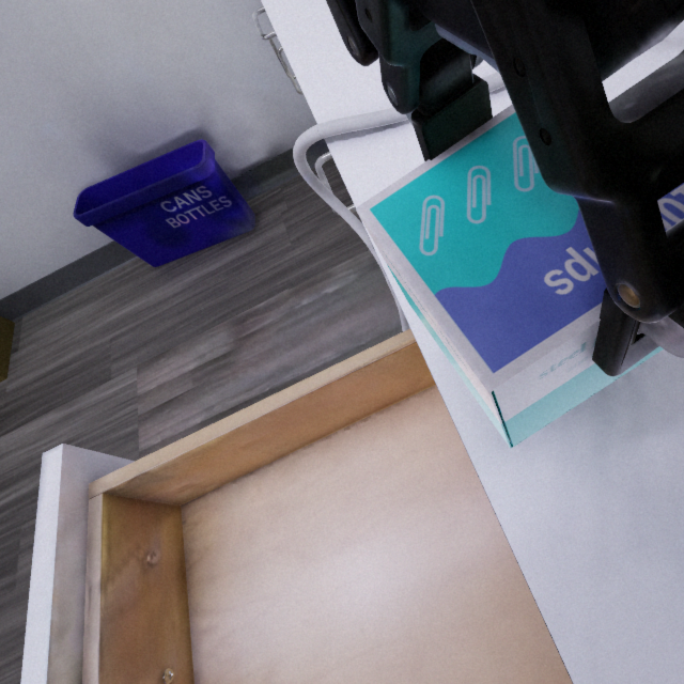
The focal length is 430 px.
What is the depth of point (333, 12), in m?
0.11
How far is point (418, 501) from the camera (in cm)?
33.7
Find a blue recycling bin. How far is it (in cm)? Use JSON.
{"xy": [143, 204], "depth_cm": 142.6}
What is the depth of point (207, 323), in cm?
148.2
